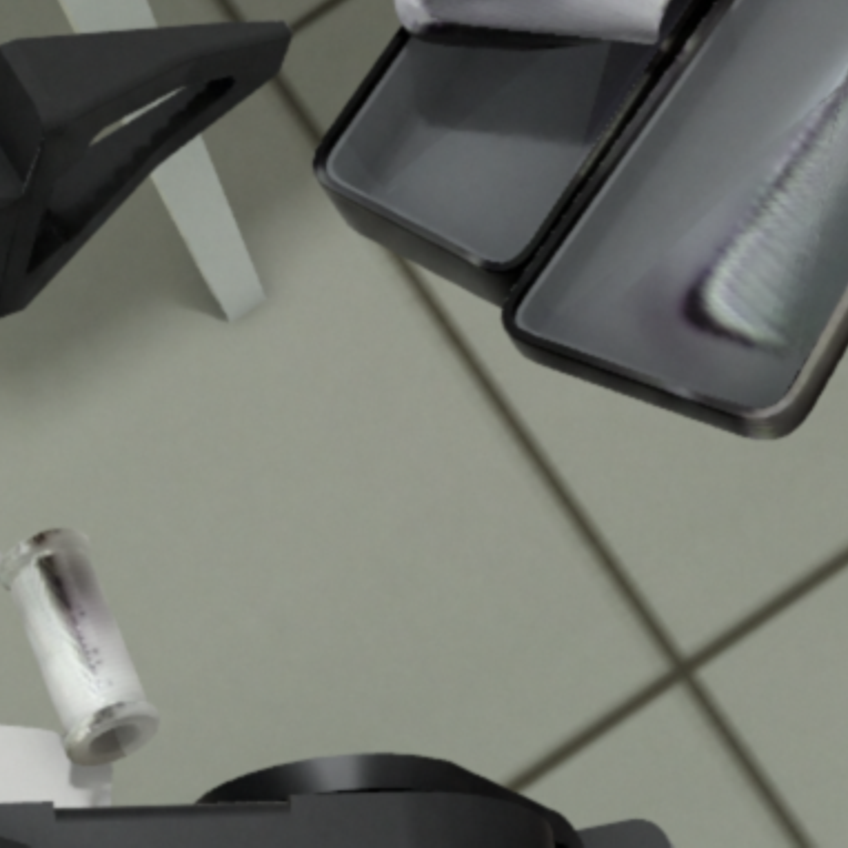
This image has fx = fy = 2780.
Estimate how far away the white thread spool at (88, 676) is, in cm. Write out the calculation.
Physical span ≈ 5.3 cm
Endpoints: (32, 535), (121, 758)
Span in the image = √((121 − 32)² + (758 − 535)²) = 240 px
Depth = focal length × physical span ÷ span in the image = 2780 × 5.3 ÷ 240 = 61.4 cm
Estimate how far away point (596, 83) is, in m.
0.653
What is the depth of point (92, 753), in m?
0.604
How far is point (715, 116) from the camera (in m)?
0.629
